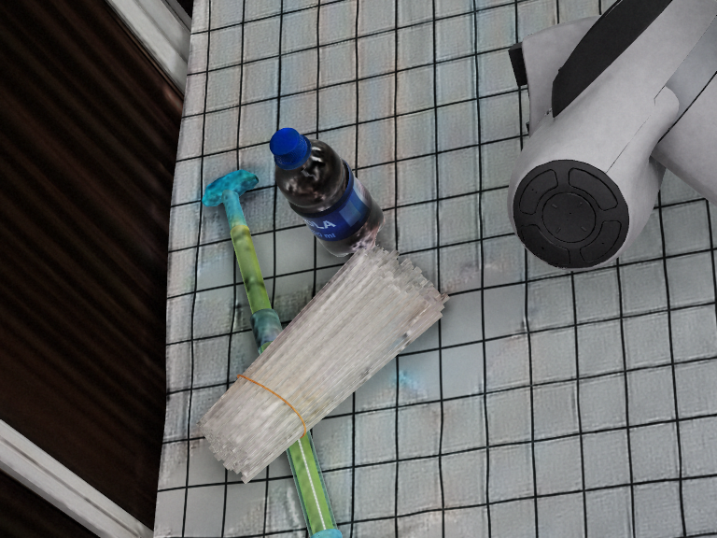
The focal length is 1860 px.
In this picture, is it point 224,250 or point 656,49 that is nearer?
point 656,49

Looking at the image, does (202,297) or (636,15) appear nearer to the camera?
(636,15)

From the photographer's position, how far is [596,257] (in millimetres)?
1081

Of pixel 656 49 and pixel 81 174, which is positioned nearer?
pixel 656 49

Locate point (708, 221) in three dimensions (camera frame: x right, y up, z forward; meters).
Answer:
(0.275, 0.037, 1.466)

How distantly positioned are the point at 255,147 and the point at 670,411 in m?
0.476

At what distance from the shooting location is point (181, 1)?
2.488m

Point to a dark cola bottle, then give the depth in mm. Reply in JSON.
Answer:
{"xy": [324, 181], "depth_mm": 1469}

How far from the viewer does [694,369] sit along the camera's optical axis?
1.413 meters

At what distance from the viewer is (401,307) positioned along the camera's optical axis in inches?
58.57

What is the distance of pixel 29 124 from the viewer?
1.547 metres

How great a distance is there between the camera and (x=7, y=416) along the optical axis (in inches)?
56.66

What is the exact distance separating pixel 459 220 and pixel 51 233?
0.340m

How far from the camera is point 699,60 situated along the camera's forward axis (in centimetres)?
106.6

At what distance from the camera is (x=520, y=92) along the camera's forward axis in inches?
62.60

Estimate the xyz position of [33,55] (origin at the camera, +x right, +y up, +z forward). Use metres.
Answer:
(-0.275, 0.180, 1.573)

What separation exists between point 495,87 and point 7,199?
425 millimetres

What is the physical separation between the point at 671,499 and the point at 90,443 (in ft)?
1.605
